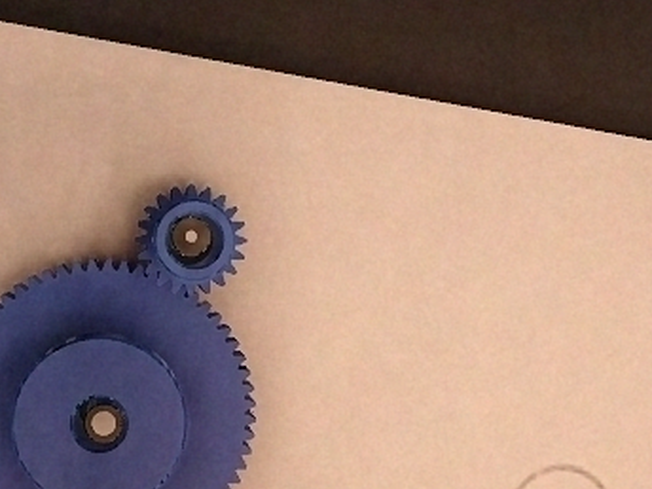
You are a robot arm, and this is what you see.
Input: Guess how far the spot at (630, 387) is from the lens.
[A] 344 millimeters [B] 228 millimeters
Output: [B] 228 millimeters
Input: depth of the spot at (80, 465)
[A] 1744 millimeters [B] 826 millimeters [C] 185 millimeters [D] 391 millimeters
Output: [C] 185 millimeters
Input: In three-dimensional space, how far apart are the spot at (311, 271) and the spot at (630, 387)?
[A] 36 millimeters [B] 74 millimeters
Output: [B] 74 millimeters
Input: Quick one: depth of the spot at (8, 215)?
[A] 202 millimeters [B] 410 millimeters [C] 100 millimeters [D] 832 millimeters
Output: [A] 202 millimeters
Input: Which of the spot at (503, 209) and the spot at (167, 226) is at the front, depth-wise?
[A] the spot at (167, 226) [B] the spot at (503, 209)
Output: [A] the spot at (167, 226)
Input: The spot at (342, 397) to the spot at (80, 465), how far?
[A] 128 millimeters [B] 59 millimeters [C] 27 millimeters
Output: [B] 59 millimeters
